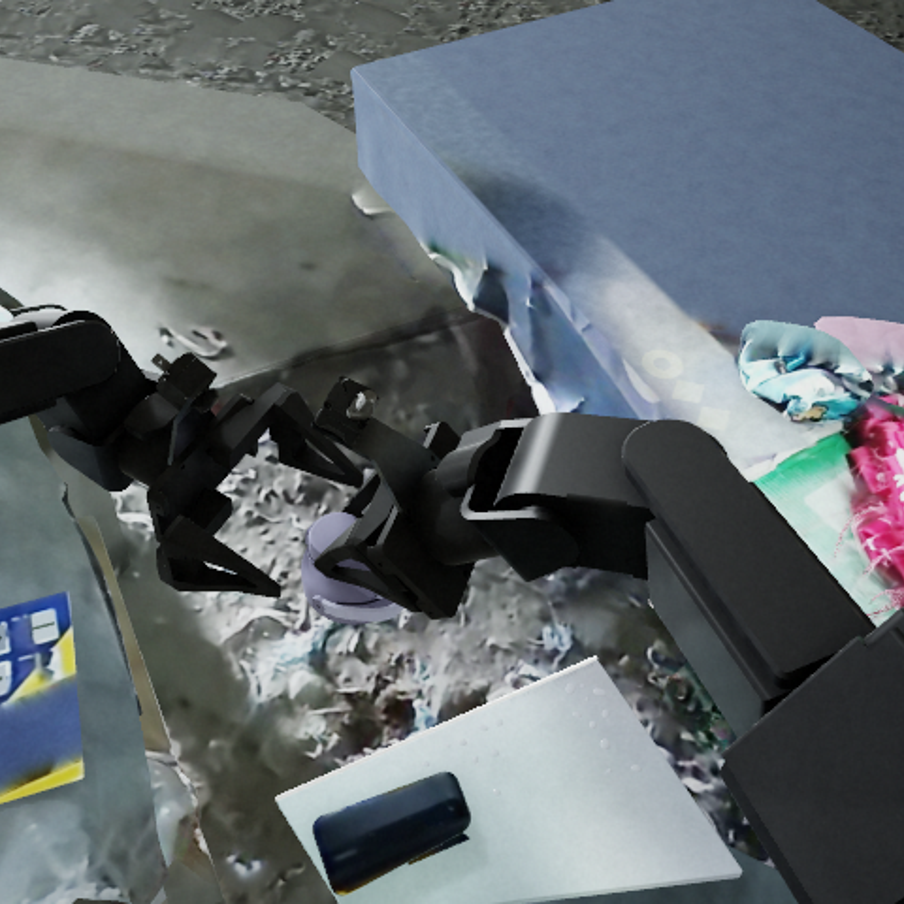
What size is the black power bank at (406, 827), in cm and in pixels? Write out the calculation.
Real span ~ 12.7 cm
Opposite edges: (322, 859), (466, 805)
Apparent span = sqrt((466 - 322)**2 + (859 - 805)**2) = 154 px
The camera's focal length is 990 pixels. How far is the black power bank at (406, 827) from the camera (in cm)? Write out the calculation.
Depth = focal length * real span / apparent span = 990 * 12.7 / 154 = 81.6 cm
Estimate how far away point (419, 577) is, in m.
0.543
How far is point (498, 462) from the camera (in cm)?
53.5
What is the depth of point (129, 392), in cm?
67.8
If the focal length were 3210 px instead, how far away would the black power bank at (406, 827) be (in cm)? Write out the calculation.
Depth = focal length * real span / apparent span = 3210 * 12.7 / 154 = 264.7 cm
